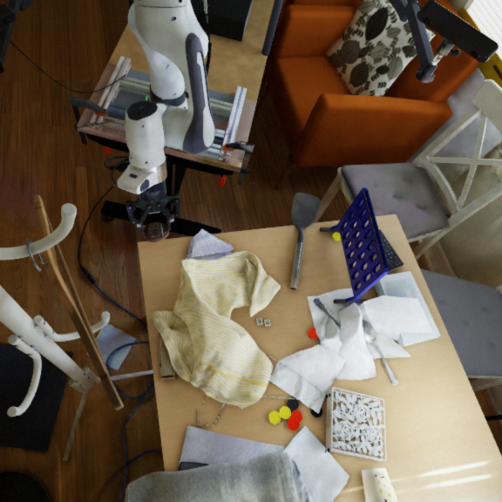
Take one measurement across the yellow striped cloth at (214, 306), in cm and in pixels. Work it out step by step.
True size ≈ 38.7 cm
Edges: (206, 395), (219, 258)
Size in pixels = √((219 − 206)² + (395 − 258)²) = 138 px
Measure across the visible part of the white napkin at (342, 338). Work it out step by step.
True size ≈ 26.4 cm
Edges: (331, 292), (353, 379)
Size in pixels = √((353 − 331)² + (379 − 292)²) = 90 px
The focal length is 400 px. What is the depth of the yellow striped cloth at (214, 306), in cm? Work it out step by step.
Distance = focal length × true size ÷ size in pixels = 400 × 38.7 ÷ 138 = 112.2 cm
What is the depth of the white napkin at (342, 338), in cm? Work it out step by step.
Distance = focal length × true size ÷ size in pixels = 400 × 26.4 ÷ 90 = 117.3 cm
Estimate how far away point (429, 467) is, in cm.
106.7
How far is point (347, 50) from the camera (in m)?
2.090
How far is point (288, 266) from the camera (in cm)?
128.3
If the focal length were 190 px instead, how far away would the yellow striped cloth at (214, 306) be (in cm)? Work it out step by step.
Distance = focal length × true size ÷ size in pixels = 190 × 38.7 ÷ 138 = 53.3 cm
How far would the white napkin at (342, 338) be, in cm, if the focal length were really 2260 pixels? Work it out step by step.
Distance = focal length × true size ÷ size in pixels = 2260 × 26.4 ÷ 90 = 662.9 cm
